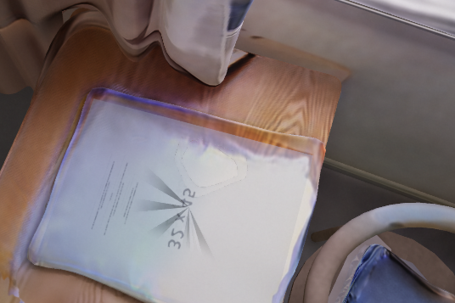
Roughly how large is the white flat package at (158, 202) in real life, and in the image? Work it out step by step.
Real size ≈ 43.2 cm
Opposite edges: (66, 173), (290, 245)
Size in the image = √((290 − 66)² + (245 − 173)²) = 235 px
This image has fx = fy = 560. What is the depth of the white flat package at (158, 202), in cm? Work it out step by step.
Depth = focal length × real size / size in the image = 560 × 43.2 / 235 = 102.9 cm
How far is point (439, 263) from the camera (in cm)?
133.9
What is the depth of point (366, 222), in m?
1.09
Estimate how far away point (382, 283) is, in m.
1.24
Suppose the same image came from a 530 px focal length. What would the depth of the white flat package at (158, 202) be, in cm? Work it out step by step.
Depth = focal length × real size / size in the image = 530 × 43.2 / 235 = 97.4 cm
